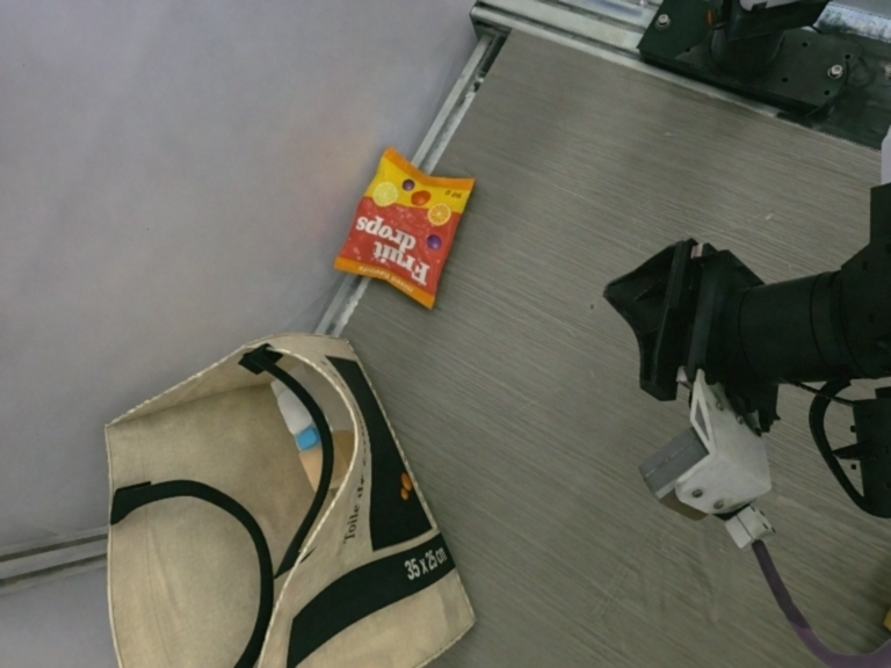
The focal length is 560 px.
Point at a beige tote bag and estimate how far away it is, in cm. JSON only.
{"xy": [309, 565], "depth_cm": 43.9}
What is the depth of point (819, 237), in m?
0.550
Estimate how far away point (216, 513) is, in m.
0.517
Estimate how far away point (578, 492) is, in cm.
58.2
